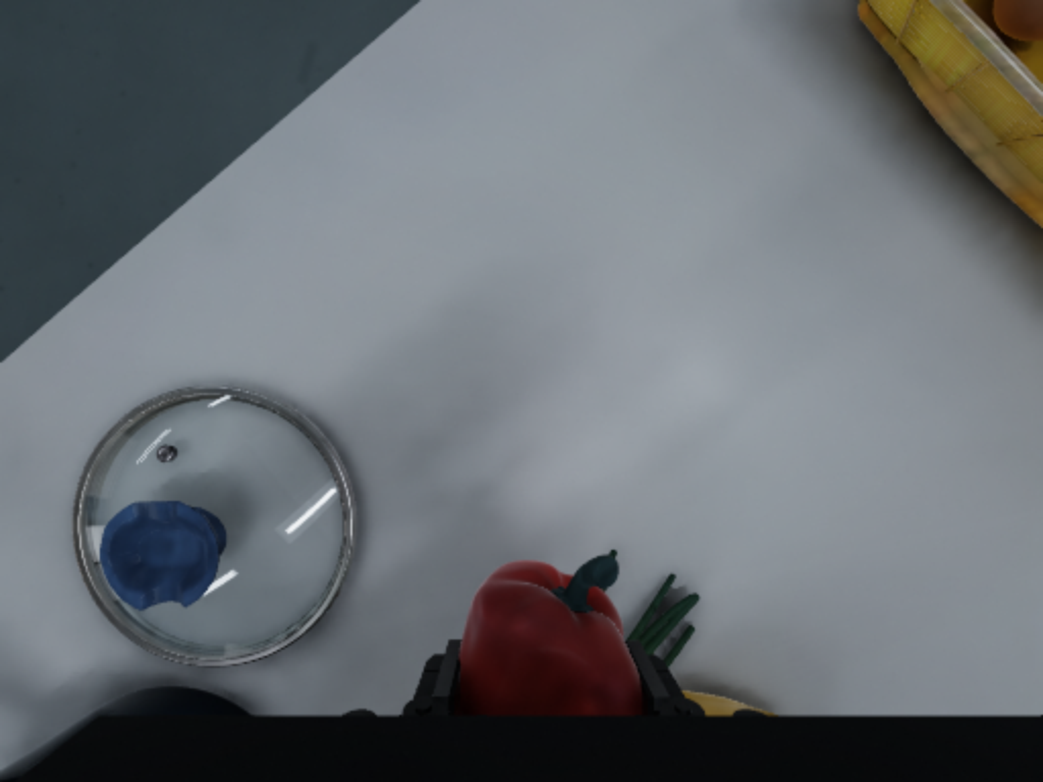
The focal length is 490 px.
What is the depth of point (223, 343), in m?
0.31
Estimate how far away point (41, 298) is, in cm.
105.9
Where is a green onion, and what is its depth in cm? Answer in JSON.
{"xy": [661, 628], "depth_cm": 29.7}
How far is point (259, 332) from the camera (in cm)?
30.8
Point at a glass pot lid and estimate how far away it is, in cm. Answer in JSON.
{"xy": [237, 548], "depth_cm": 28.5}
